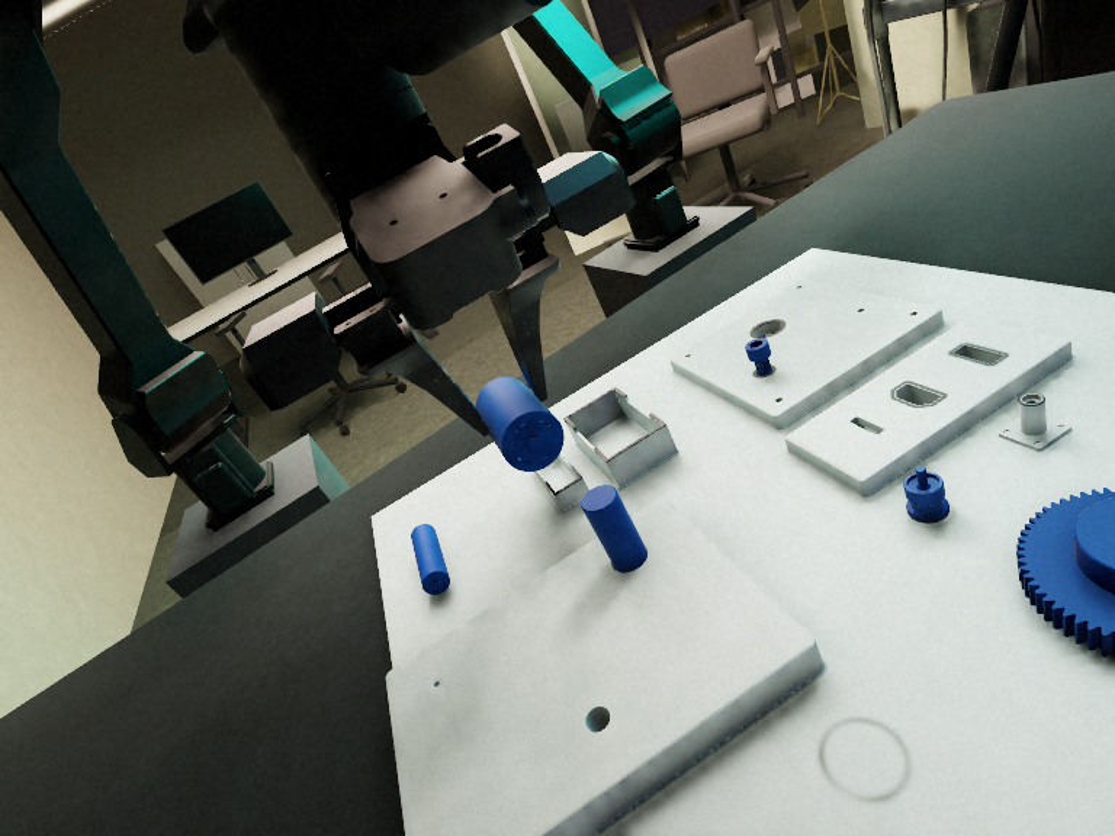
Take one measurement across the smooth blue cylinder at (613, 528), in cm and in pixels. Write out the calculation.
Real size: about 4.0 cm
Endpoints: (593, 487), (634, 570)
Size in the image = sqrt((634 - 593)^2 + (570 - 487)^2) = 93 px
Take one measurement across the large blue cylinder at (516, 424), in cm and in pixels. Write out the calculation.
Real size: about 3.1 cm
Endpoints: (493, 440), (544, 406)
Size in the image = sqrt((544 - 493)^2 + (440 - 406)^2) = 61 px
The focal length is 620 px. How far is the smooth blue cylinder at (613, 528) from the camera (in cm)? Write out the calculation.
Depth = focal length * real size / size in the image = 620 * 4.0 / 93 = 26.7 cm
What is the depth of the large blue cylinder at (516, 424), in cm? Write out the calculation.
Depth = focal length * real size / size in the image = 620 * 3.1 / 61 = 31.5 cm
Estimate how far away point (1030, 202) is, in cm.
40.3
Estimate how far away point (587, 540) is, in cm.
31.0
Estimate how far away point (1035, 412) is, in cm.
23.8
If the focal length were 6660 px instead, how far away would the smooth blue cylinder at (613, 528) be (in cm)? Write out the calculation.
Depth = focal length * real size / size in the image = 6660 * 4.0 / 93 = 286.5 cm
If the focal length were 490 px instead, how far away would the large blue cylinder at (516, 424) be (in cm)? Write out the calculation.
Depth = focal length * real size / size in the image = 490 * 3.1 / 61 = 24.9 cm
